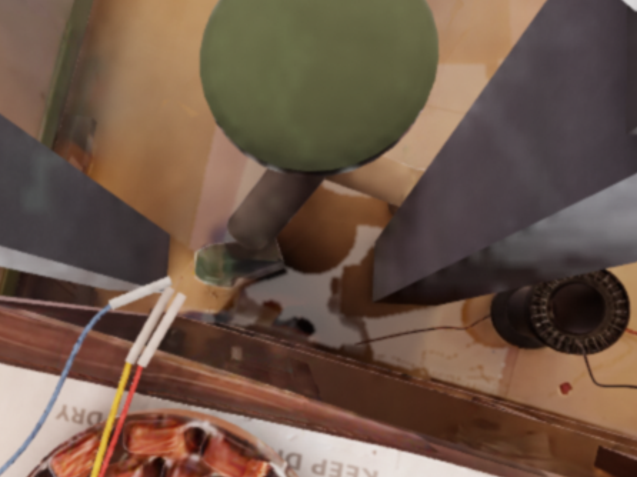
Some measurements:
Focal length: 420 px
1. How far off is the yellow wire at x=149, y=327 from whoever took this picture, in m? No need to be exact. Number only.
0.15
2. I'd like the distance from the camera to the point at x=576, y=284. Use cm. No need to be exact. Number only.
82
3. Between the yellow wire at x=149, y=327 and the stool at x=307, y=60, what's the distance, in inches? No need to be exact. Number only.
19
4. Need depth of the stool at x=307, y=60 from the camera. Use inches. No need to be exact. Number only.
22
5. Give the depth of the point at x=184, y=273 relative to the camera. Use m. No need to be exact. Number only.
0.96
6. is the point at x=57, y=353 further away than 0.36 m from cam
no
